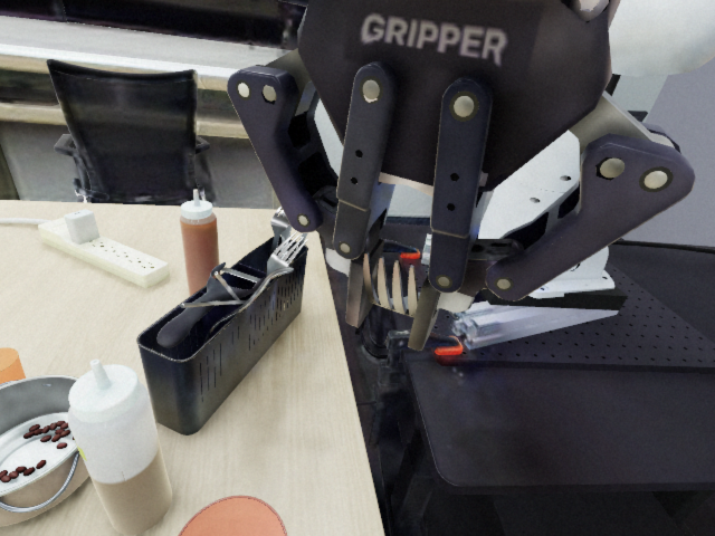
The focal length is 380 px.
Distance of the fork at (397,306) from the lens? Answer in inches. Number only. 6.3
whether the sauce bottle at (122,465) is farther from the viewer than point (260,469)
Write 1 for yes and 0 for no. 0
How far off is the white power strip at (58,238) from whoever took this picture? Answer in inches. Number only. 25.0
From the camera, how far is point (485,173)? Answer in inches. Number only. 4.2
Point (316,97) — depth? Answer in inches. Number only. 5.4
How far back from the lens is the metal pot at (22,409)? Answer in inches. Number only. 14.5
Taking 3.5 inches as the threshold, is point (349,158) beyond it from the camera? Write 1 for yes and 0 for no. 1
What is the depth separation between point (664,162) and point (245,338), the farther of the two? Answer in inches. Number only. 13.5
